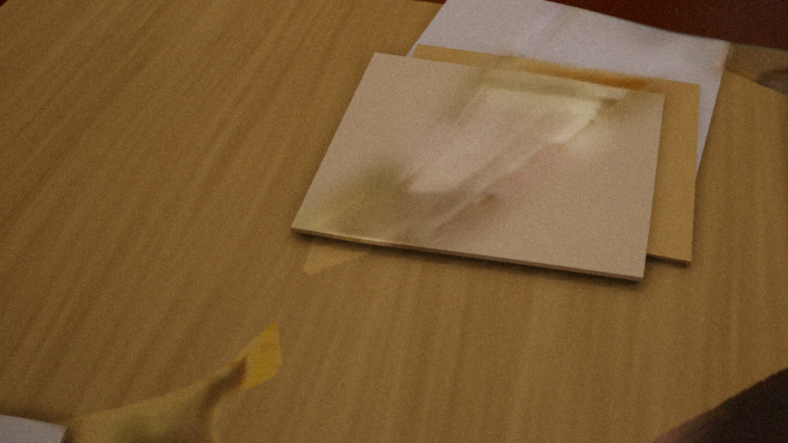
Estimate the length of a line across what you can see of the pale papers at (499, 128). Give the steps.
Physical span ≈ 16.6 cm
Endpoints: (350, 102), (699, 165)
Span in pixels = √((699 - 350)² + (165 - 102)²) = 355 px
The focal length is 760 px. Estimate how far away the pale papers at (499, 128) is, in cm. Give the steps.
Depth = focal length · physical span / span in pixels = 760 · 16.6 / 355 = 35.5 cm
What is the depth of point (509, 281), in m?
0.308
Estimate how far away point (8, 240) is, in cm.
32.7
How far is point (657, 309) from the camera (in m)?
0.298
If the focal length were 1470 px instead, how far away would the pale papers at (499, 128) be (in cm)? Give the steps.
Depth = focal length · physical span / span in pixels = 1470 · 16.6 / 355 = 68.7 cm
